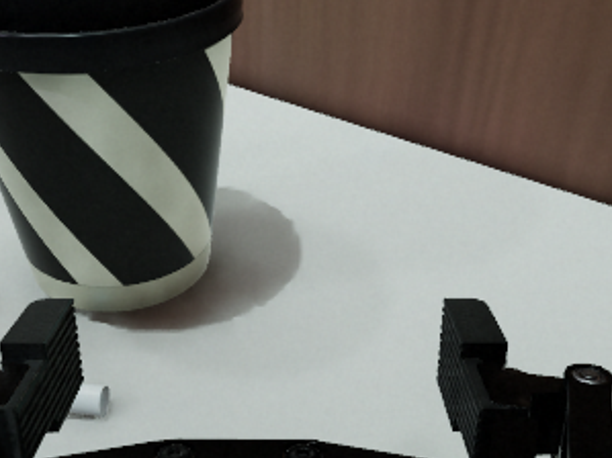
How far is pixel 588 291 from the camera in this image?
270 millimetres

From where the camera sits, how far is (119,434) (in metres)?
0.21

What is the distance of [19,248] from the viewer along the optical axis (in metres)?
0.28

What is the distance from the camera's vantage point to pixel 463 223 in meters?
0.30

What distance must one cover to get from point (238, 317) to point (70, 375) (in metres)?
0.11

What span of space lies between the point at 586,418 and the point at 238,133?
0.900 ft

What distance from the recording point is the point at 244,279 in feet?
0.88

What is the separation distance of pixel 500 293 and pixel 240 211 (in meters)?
0.11

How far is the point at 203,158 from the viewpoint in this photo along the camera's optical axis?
236 mm

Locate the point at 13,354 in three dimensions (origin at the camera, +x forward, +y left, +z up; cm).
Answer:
(12.8, 5.0, -2.2)

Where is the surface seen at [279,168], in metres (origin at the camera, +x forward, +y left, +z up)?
(0.336, 0.012, 0.026)

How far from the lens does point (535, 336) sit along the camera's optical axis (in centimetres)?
24.9

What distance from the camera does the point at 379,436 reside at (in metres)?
0.21

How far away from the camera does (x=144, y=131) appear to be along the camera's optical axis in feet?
0.69

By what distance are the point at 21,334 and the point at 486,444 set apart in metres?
0.08

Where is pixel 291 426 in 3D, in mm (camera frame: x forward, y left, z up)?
(212, 4, -56)

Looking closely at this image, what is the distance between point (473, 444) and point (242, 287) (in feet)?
0.51
